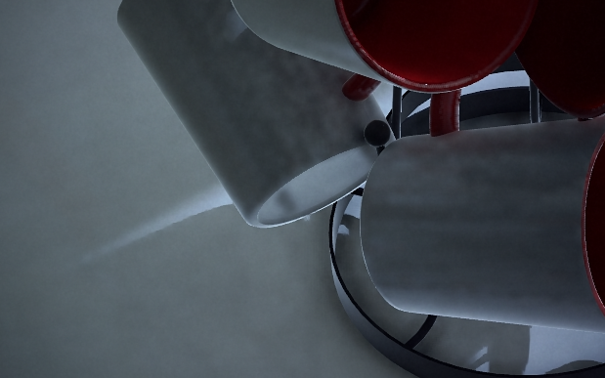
1. Need depth of the surface at (108, 83) from the camera.
around 1241mm
2. Has the surface at (117, 308) got more than 500mm of space between it and the camera? Yes or no?
yes
3. what is distance of the surface at (417, 13) to the camera
around 917mm
4. Could you estimate how far the surface at (3, 154) is from the camera?
around 1211mm
5. Does the surface at (414, 189) or the surface at (134, 128) sit farther from the camera?
the surface at (134, 128)
6. How much distance separates the camera from the surface at (482, 349)?
around 1091mm
7. how far between the surface at (3, 154) and the surface at (414, 189)
around 332mm
8. From the surface at (482, 349), how far is the surface at (134, 128)?
around 236mm
